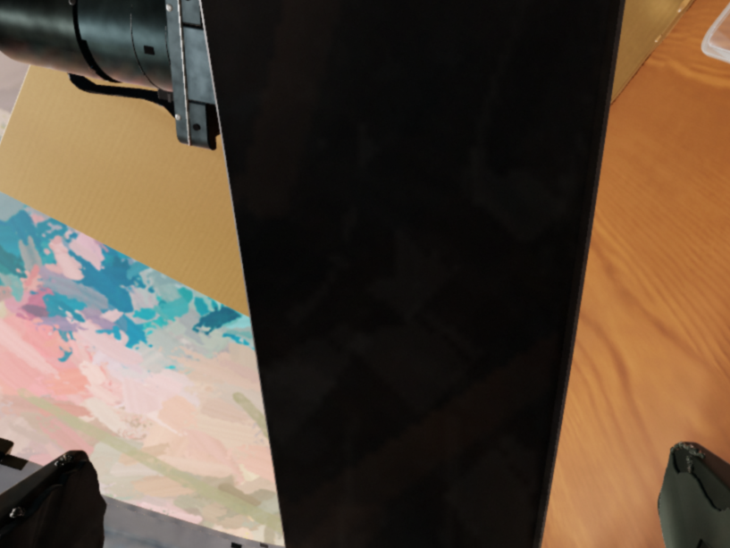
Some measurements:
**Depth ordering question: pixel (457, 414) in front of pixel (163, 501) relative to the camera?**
Yes

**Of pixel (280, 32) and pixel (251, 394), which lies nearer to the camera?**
pixel (280, 32)

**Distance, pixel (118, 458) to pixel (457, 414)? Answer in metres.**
1.123

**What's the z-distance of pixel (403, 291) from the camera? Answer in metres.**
0.089

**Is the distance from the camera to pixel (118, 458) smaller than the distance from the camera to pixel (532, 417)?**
No

